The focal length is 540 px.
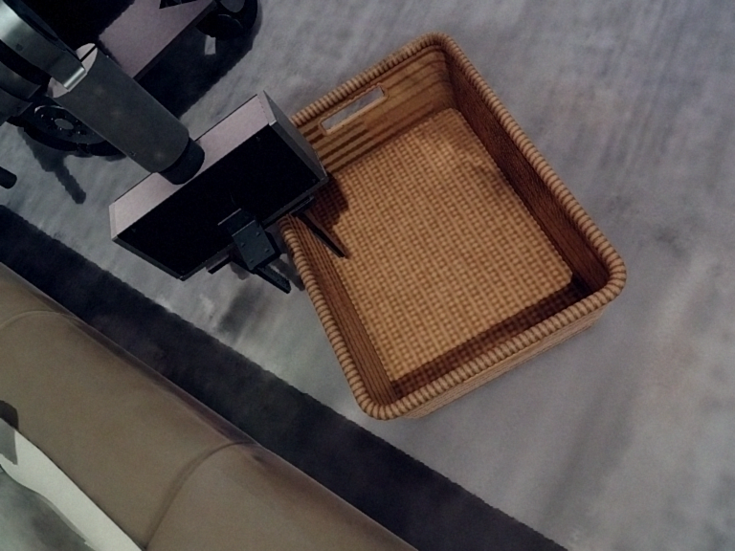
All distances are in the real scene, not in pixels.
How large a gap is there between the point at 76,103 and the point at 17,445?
0.809 ft

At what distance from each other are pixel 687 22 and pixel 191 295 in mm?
678

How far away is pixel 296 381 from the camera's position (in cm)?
62.5

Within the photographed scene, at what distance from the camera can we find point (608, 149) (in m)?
0.601

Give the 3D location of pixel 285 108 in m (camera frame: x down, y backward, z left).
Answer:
(-0.235, -0.764, 0.115)

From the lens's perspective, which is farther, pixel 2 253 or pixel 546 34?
pixel 2 253

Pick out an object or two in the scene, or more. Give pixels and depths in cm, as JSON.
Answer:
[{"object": "brown woven basket", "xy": [420, 312], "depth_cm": 59.9}]

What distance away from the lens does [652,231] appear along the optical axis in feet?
1.832

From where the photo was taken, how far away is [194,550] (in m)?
0.331

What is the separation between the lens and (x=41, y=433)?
0.395m

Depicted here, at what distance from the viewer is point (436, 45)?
1.890ft

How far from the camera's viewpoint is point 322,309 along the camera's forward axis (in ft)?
1.656

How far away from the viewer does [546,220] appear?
552 millimetres

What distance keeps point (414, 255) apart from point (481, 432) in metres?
0.205

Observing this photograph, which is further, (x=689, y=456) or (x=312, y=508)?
(x=689, y=456)

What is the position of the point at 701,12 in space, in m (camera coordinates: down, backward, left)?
(-0.299, -0.619, -0.381)

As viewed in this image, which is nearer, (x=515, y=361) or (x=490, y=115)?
(x=515, y=361)

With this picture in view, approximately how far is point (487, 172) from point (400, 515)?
0.383 m
